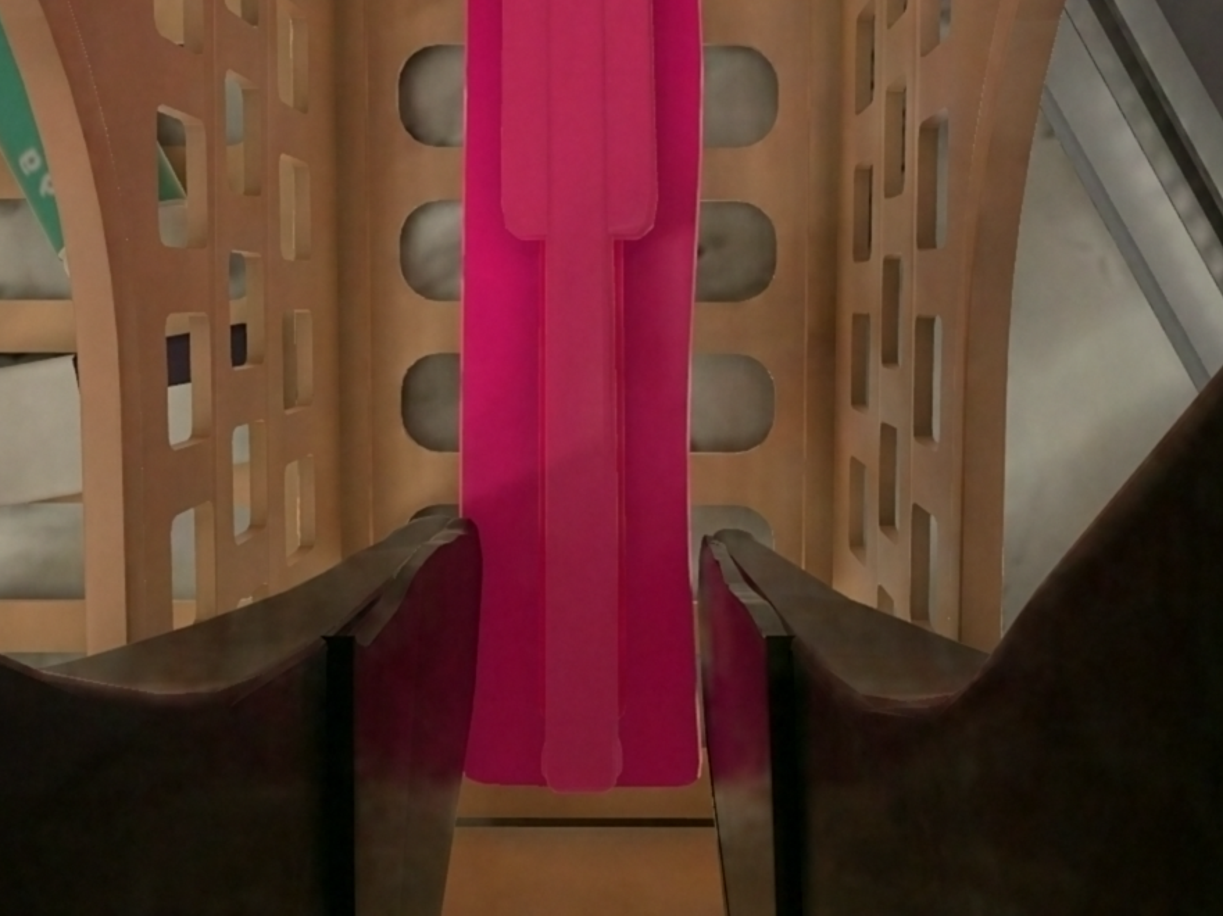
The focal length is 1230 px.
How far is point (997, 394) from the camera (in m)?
0.11
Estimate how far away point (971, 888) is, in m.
0.04
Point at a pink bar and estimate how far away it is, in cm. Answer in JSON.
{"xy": [590, 40], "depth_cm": 12.9}
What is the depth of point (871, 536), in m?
0.16
